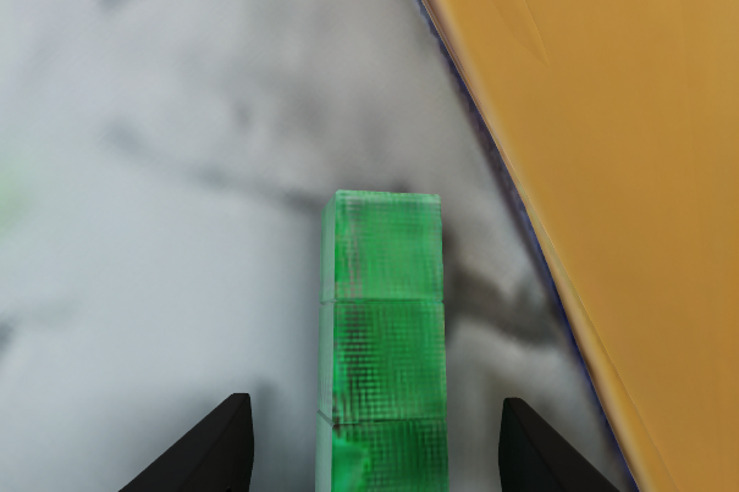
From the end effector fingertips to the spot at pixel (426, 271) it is 2.8 cm.
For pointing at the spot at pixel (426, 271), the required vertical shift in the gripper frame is up.
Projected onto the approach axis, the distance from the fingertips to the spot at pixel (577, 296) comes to 2.8 cm.
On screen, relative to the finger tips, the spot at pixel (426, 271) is higher.
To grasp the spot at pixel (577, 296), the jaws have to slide right.
